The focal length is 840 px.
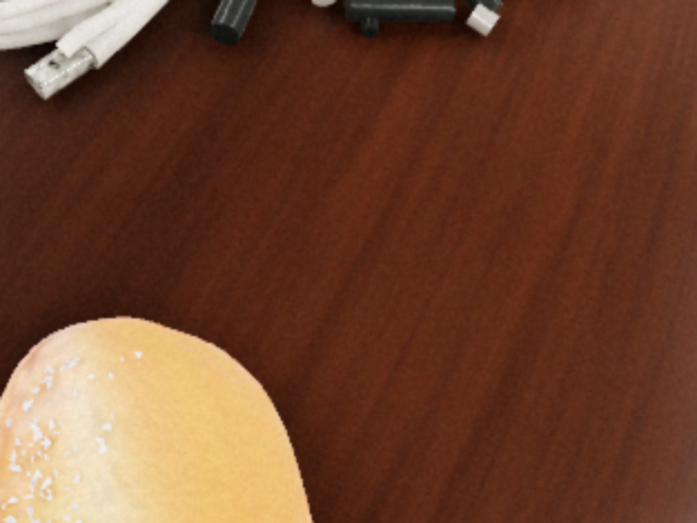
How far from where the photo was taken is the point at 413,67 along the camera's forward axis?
28.9 centimetres

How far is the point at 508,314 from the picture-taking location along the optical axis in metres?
0.253

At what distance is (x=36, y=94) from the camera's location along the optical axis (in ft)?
0.838

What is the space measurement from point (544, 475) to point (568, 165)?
10.7cm

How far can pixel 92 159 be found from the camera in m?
0.248

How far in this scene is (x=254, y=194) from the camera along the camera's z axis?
0.253 meters

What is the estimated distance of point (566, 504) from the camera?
23.0 centimetres

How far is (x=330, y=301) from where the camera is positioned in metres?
0.242

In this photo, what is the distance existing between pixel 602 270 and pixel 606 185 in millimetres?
33

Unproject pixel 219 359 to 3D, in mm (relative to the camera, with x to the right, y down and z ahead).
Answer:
(-30, 23, 194)

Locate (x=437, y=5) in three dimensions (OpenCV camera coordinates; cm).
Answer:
(3.4, -8.9, 28.9)

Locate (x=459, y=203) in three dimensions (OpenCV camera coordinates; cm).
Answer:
(3.5, -1.8, 26.7)

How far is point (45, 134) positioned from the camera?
0.818 feet

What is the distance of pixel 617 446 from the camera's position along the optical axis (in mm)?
241

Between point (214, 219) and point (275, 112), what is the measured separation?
0.147 ft

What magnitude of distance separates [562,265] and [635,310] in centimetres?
2.8
